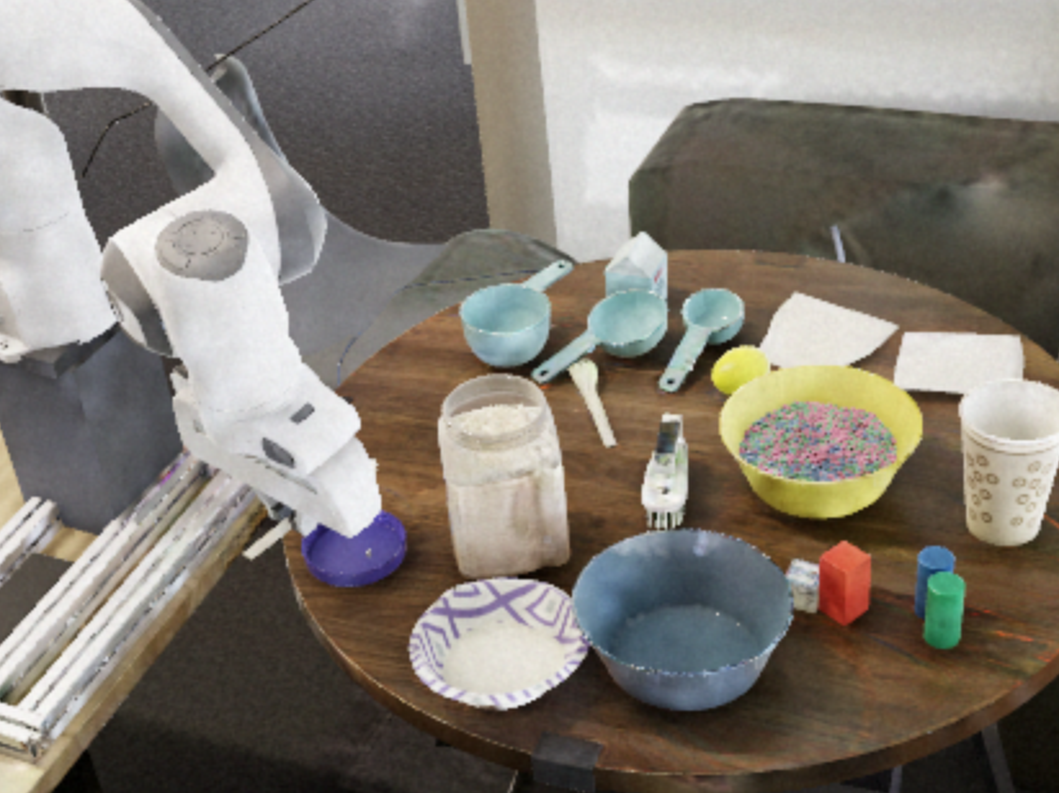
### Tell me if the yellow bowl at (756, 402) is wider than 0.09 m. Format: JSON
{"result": true}

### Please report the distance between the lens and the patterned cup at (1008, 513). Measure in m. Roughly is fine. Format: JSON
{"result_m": 1.5}

